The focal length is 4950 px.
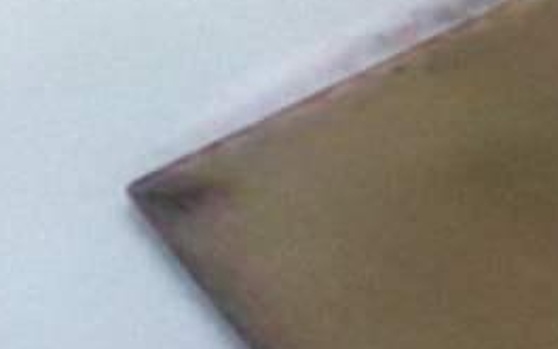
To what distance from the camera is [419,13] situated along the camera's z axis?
1.126m

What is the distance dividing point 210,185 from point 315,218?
25 mm

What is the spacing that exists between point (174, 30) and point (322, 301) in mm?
84

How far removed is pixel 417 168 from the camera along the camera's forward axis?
1094 mm

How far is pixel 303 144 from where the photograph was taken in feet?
3.599

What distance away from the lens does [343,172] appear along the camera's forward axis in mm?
1093

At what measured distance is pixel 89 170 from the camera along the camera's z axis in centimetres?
109.7

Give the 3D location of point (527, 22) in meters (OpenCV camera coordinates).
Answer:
(0.056, -0.034, 1.119)

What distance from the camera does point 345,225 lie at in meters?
1.085

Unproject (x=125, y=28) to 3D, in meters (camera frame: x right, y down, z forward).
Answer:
(-0.035, -0.033, 1.121)

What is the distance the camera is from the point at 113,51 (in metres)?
1.117

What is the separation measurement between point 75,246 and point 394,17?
0.316 ft

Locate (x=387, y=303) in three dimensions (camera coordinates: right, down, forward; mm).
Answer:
(24, 28, 1073)

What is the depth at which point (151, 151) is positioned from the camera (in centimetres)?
110.1

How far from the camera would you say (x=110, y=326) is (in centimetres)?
107.3

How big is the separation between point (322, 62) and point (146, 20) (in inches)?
1.63
